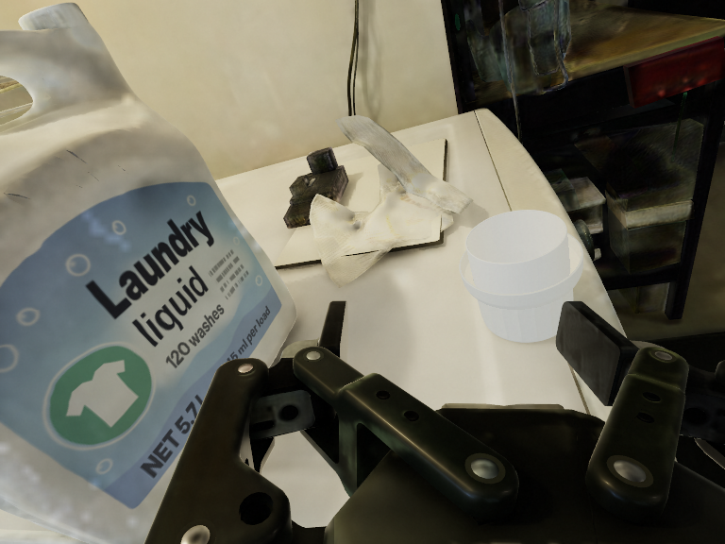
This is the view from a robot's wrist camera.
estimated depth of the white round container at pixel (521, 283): 21.9 cm
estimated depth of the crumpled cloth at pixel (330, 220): 42.3 cm
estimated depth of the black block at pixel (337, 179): 51.5 cm
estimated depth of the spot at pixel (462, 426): 8.8 cm
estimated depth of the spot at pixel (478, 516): 6.6 cm
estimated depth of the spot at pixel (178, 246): 23.1 cm
